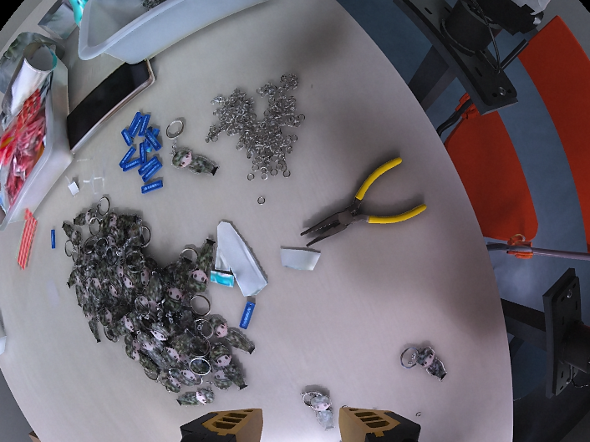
Question: how far ahead along the gripper direction is the white paper scrap at 305,256
Report lengths in millimetres.
Answer: 99 millimeters.

Question: Determine whether the camouflage keychain at 322,417 is positioned to the right of the gripper in the frame.
Answer: Yes.

Question: To line the hand up with the white paper scrap at 305,256, how far left or right, and how far up or down, in millimetres?
Answer: 4 millimeters to the right, then 107 millimeters up.

Question: Tell me the sideways offset of the point at 129,134 relative to the end effector. Report lengths in millimetres.
Answer: 221 millimeters to the left.

Question: distance gripper fingertips→the point at 265,42, in millimetres?
Answer: 381 millimeters.

Question: Tell me the along-axis distance from the gripper's tips to the camouflage keychain at 322,417. Report lengths in millimetres.
Answer: 110 millimeters.

